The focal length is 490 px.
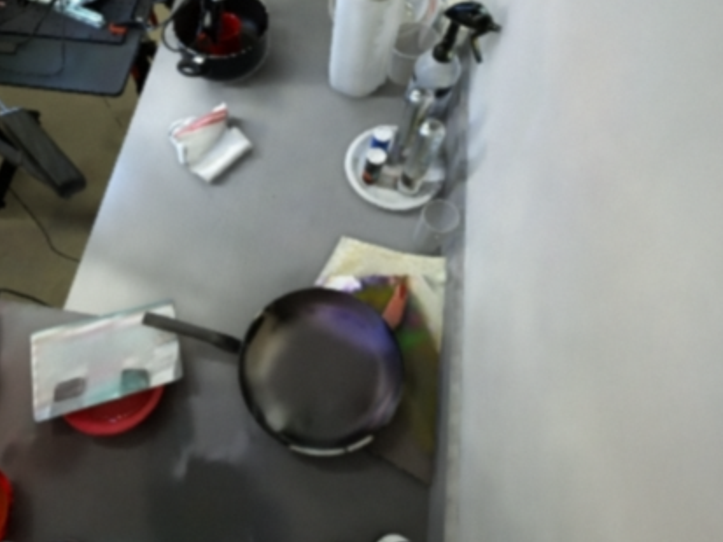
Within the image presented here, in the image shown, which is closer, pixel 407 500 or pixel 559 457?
pixel 559 457

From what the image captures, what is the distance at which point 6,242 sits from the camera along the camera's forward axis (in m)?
1.860

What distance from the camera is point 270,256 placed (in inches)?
41.39

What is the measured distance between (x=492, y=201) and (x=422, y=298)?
0.829ft

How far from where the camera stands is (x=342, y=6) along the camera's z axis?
1.020 metres

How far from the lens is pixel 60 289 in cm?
182.9

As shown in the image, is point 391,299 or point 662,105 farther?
point 391,299

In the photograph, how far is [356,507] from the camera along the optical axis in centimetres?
90.4

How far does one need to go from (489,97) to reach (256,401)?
74.3cm

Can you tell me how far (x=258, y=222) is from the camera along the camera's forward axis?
107.6 centimetres

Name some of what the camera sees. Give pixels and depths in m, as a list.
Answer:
- frying pan [322, 376]: 0.971 m
- clear cup [435, 224]: 1.103 m

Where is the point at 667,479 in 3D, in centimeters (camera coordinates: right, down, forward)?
(21.6, 15.2, 42.2)

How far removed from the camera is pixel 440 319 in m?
1.030

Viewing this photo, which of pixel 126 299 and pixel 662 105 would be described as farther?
pixel 126 299

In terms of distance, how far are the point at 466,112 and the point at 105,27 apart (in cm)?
94.8

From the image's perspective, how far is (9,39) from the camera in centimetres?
111.9

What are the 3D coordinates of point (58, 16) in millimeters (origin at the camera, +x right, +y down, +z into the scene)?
(-822, -695, 1151)

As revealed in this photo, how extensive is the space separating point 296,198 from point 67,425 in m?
0.676
